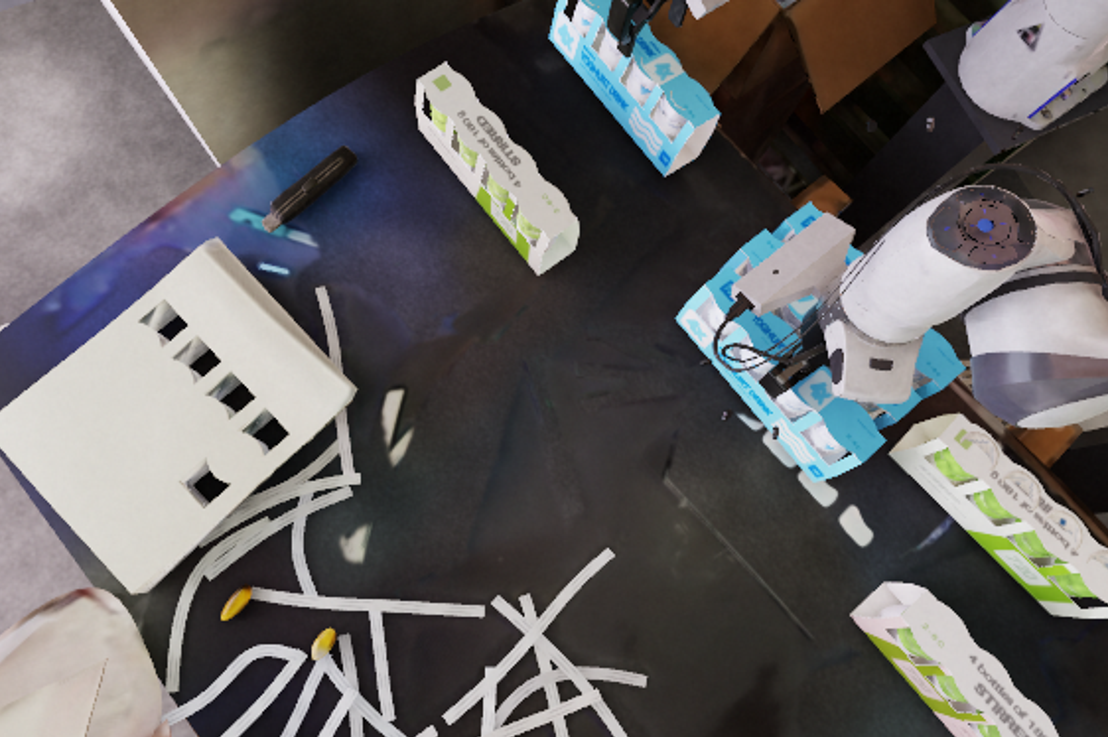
Prompt: What's the span of the yoghurt bottle pack at <454, 125> along its longest direction (cm)?
Response: Measured end to end, the yoghurt bottle pack at <454, 125> is approximately 28.8 centimeters.

Prompt: How far away does the yoghurt bottle pack at <454, 125> sit from the point where this was shot (cm)?
Response: From where the picture was taken, the yoghurt bottle pack at <454, 125> is about 89.4 centimeters away.

